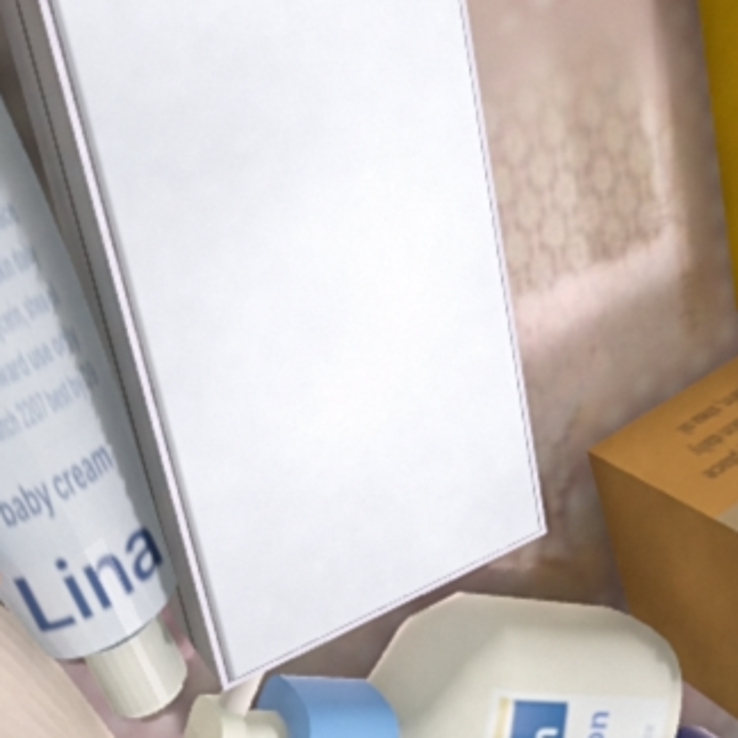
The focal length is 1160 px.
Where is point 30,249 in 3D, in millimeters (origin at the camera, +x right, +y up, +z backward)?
(-73, 26, -250)

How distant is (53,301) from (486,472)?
113 mm

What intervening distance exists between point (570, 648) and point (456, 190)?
138 millimetres

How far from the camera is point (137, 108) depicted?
0.225 m

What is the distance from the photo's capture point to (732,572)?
322 millimetres

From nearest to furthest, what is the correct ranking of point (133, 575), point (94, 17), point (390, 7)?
point (94, 17) < point (390, 7) < point (133, 575)

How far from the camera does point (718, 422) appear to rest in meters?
0.354

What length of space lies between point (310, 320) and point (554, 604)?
5.56 inches

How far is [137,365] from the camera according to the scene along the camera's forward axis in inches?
9.47

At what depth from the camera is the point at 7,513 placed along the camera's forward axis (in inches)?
9.92

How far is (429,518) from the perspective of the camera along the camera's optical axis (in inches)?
11.33

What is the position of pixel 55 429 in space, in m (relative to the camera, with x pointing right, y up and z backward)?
(-0.068, -0.013, -0.253)

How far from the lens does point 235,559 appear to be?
0.265m

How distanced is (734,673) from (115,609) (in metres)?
0.187

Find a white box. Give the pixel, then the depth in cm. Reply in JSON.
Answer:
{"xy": [313, 171], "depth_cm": 24.7}

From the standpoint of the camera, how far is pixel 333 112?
0.245 meters

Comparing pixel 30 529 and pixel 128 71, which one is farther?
pixel 30 529
